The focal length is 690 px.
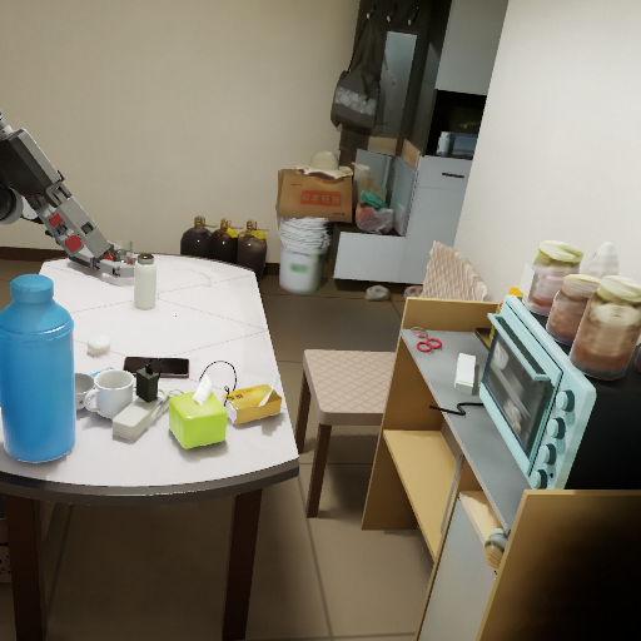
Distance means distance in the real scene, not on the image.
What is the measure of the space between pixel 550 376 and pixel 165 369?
3.095ft

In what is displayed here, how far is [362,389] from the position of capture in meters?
2.396

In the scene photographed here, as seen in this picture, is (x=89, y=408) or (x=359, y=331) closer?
(x=89, y=408)

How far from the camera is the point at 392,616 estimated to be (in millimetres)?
2110

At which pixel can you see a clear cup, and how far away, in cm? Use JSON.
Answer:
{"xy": [118, 254], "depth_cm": 221.9}

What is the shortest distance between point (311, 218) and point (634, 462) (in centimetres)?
285.6

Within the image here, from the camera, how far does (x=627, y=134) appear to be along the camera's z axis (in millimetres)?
1735

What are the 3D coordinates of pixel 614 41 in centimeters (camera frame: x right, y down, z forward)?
(76.4, -72.5, 180.8)

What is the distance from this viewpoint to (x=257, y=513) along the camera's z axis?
1.764 m

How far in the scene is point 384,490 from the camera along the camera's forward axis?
2360 mm

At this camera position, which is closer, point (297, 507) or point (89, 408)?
point (89, 408)

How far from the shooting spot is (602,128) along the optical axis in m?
1.840

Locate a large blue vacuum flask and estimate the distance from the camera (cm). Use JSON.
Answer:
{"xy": [30, 347], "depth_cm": 129.7}

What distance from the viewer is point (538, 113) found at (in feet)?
7.146

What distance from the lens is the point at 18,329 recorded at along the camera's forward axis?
1287 mm

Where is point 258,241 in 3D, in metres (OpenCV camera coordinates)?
(-0.365, -0.469, 4.096)

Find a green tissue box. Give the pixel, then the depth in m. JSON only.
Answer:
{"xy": [207, 416], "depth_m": 1.502}

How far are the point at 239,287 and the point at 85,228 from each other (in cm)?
99.6

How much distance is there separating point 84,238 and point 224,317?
79.7cm

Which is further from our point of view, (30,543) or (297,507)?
(297,507)
